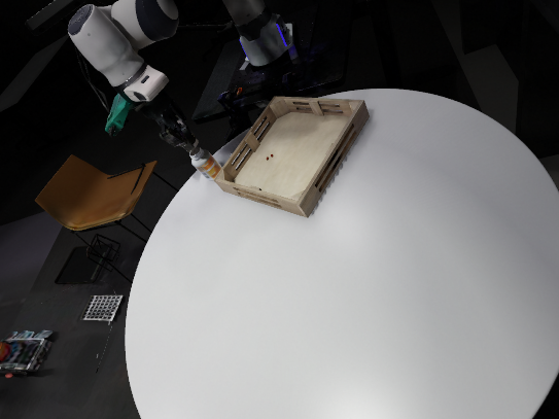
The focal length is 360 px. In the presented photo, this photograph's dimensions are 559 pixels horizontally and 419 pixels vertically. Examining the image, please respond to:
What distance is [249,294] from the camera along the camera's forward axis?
0.722 metres

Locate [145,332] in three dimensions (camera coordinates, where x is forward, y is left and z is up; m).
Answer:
(0.789, 0.301, -0.276)

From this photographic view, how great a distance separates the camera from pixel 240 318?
700mm

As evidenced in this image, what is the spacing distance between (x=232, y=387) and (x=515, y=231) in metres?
0.536

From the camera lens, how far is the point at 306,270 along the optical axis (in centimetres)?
69.6

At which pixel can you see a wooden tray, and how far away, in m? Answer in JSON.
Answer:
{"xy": [316, 139], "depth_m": 0.891}

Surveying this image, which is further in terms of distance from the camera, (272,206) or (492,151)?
(272,206)

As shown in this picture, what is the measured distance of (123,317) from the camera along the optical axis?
2334 millimetres

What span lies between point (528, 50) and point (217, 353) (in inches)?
58.28

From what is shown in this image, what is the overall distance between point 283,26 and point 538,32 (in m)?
0.887

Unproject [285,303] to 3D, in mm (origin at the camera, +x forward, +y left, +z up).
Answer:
(675, -11, -178)

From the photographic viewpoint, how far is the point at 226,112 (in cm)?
121.7

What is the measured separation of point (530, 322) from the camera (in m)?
0.495

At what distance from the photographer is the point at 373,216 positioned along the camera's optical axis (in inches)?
27.47

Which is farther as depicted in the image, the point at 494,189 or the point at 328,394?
the point at 494,189

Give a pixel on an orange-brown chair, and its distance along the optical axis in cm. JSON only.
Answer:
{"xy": [103, 200], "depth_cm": 191.8}

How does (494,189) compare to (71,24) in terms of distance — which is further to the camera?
(71,24)

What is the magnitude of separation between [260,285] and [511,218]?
1.487 feet

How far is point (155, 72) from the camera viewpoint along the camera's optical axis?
28.89 inches

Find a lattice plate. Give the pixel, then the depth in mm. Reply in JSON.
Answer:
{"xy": [106, 305], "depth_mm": 2428}
